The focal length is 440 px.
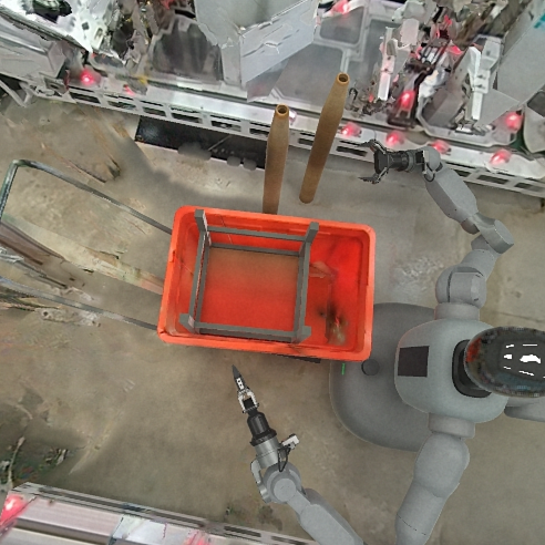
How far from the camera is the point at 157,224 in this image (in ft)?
5.126

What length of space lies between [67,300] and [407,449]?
1263 millimetres

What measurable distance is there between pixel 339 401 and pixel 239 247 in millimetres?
682

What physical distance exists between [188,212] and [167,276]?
0.766 ft

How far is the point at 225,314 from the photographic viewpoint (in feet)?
5.311

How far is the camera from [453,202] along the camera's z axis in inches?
57.65

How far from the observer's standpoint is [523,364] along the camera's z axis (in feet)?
2.521

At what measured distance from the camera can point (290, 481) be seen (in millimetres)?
1050

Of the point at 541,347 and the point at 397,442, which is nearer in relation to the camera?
the point at 541,347

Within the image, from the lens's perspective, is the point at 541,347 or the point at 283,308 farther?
the point at 283,308

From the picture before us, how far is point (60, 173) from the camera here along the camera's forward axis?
123.5 cm

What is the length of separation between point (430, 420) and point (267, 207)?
1.045 m

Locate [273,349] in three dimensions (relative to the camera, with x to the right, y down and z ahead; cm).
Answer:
(0.2, 24.6, 141.9)

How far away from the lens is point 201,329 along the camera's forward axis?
62.31 inches

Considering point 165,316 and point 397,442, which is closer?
point 165,316

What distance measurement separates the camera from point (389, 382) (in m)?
1.626

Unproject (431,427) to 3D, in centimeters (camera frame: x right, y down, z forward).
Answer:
(40.2, 39.1, 112.7)

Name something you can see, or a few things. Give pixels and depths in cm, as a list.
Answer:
- dark platform trolley [27, 163]: 115.5 cm
- stool [263, 306]: 163.4 cm
